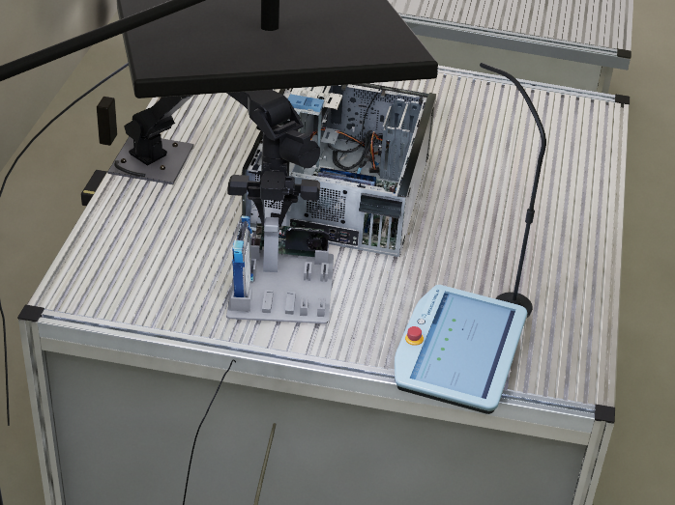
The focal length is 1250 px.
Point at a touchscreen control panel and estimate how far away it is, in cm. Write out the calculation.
Position in the image: (462, 364)
Endpoints: (404, 332), (512, 362)
Size in pixels = sqrt((512 - 404)**2 + (362 - 332)**2) = 112 px
Physical size ~ 22.6 cm
Depth = focal length * physical size / size in pixels = 1250 * 22.6 / 112 = 252.2 cm
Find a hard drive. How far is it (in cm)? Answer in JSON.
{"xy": [242, 290], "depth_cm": 256.9}
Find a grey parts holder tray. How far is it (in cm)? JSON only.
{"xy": [293, 288], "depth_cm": 266.3}
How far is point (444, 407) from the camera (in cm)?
250.9
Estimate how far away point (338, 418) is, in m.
2.596
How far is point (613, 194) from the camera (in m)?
3.059
